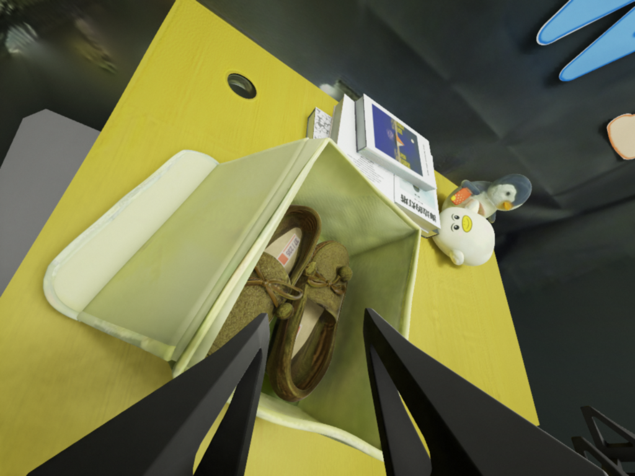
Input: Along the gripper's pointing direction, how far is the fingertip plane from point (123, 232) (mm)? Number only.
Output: 160
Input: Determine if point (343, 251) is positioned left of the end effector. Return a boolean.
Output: false
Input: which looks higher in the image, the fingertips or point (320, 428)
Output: the fingertips
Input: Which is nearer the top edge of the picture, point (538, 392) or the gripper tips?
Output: the gripper tips
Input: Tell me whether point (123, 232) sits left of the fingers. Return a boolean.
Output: true
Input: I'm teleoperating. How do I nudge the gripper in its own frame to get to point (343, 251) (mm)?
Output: right: 40, down: 100, forward: 267
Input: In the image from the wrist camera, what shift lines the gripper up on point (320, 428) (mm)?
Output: right: 3, down: 115
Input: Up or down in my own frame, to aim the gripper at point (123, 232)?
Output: down
